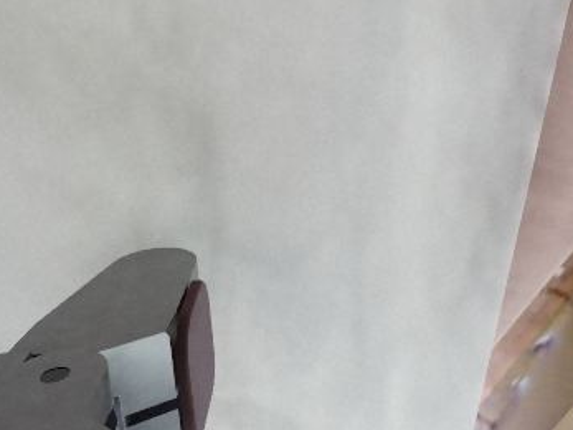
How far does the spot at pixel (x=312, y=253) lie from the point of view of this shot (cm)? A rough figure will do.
The depth is 18 centimetres.

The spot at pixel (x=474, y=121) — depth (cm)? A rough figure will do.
The depth is 14 centimetres.

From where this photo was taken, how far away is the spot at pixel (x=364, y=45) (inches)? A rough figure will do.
Depth: 5 inches.

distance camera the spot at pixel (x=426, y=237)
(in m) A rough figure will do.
0.16 metres.

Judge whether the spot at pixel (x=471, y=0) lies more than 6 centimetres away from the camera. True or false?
true

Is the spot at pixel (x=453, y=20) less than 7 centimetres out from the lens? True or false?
false

